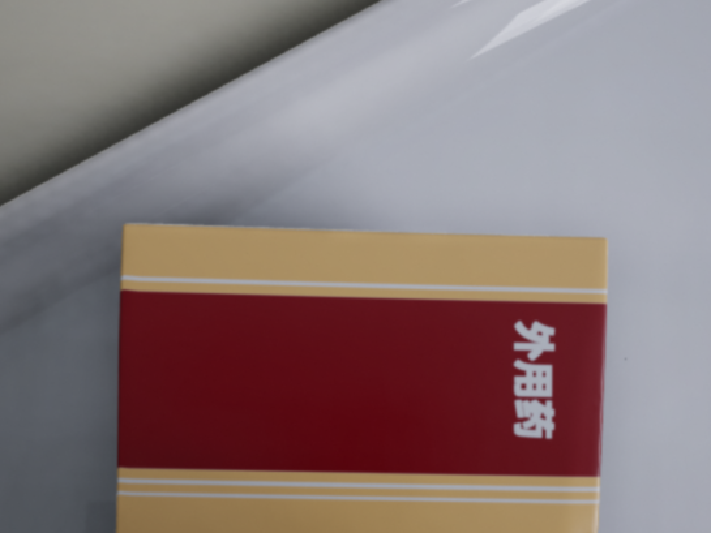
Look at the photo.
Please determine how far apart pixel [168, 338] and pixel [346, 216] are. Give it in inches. 2.5 in
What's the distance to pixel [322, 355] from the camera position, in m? 0.102 m
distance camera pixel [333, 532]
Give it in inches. 3.9 in
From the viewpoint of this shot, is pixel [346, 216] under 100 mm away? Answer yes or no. no
